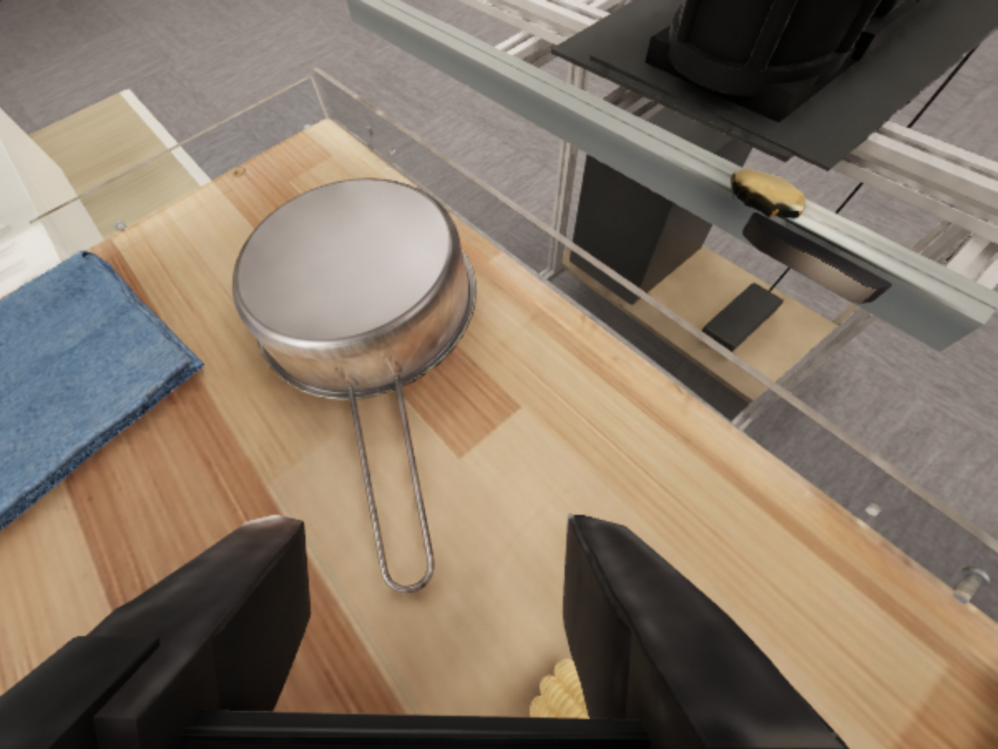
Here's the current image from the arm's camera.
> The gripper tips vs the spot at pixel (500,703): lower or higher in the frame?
In the frame, the gripper tips appear higher than the spot at pixel (500,703).
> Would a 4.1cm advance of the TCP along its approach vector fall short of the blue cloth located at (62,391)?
Yes
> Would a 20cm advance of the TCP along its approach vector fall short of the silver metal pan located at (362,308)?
No
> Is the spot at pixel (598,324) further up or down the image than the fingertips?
In the image, the spot at pixel (598,324) appears further up.
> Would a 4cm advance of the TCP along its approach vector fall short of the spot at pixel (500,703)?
No
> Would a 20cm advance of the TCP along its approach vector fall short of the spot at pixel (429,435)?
No
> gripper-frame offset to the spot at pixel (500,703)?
It's 16mm to the right, 58mm down and 21mm forward.
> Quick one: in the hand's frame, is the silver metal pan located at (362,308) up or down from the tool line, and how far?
It's 53mm up.
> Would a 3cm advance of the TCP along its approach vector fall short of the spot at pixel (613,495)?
Yes
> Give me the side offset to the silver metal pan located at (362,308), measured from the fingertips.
Estimate: 31mm to the left.
